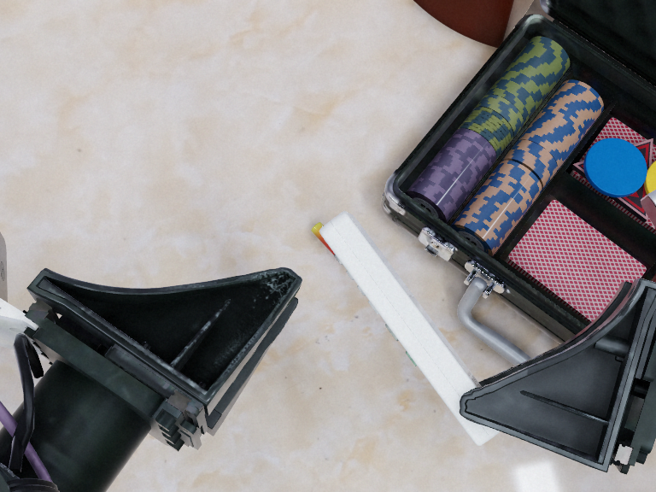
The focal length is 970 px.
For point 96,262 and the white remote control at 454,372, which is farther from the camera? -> Point 96,262
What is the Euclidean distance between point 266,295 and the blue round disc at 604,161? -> Roughly 39.4 centimeters
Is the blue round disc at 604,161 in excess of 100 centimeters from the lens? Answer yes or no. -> No
